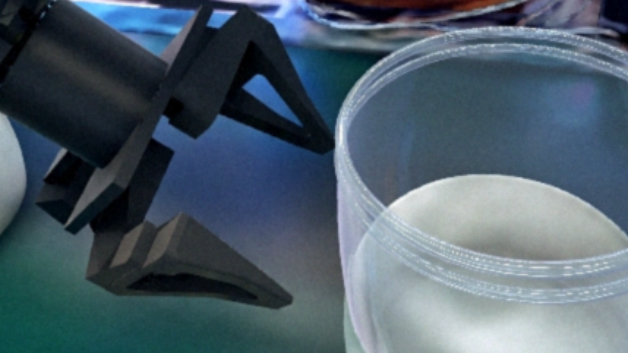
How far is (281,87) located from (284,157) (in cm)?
20.3

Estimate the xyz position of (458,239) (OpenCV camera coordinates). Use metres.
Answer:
(0.091, 0.040, 0.457)

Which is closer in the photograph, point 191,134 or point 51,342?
point 191,134

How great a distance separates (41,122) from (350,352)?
0.616 feet

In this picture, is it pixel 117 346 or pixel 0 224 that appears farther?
pixel 0 224

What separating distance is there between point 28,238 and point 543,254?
35.5 centimetres

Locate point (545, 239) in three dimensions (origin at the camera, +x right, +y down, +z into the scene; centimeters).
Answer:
(14.0, 3.8, 44.1)

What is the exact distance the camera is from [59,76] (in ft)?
0.93

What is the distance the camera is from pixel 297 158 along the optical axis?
21.81 inches

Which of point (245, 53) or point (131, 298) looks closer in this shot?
point (245, 53)

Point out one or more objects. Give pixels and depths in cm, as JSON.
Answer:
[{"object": "plastic cup", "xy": [564, 268], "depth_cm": 23.7}]

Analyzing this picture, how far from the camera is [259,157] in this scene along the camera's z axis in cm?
55.8

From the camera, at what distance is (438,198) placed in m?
0.43

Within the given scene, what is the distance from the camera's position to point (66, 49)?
0.28 metres

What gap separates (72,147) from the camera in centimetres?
30.4

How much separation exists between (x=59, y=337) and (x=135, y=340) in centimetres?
5.0

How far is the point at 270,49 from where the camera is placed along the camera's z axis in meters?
0.34

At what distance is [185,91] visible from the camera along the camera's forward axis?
30.5cm
